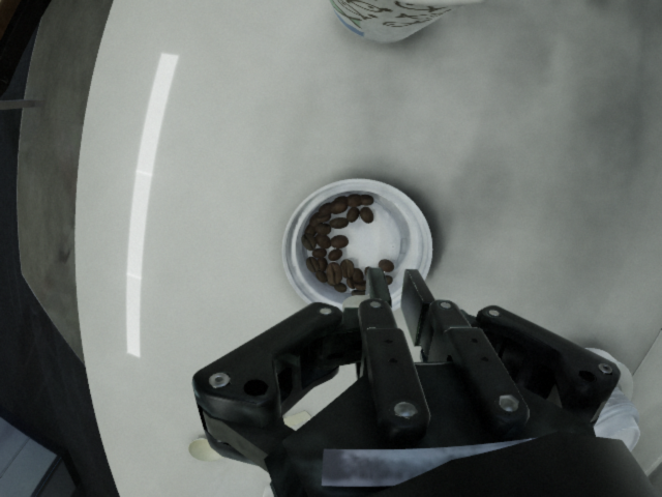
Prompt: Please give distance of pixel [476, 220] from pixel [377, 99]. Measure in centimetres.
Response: 10.3 centimetres

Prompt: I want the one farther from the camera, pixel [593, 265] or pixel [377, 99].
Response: pixel [593, 265]

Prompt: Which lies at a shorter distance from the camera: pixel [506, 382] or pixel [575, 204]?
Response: pixel [506, 382]

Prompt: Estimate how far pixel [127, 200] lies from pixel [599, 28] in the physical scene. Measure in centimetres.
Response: 37.8 centimetres

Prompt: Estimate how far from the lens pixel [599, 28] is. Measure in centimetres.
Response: 16.4 centimetres

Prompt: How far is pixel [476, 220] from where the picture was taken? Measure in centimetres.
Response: 21.9 centimetres

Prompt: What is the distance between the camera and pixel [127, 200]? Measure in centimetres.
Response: 22.0 centimetres

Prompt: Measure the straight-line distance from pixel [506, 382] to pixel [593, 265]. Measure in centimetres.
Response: 23.4 centimetres

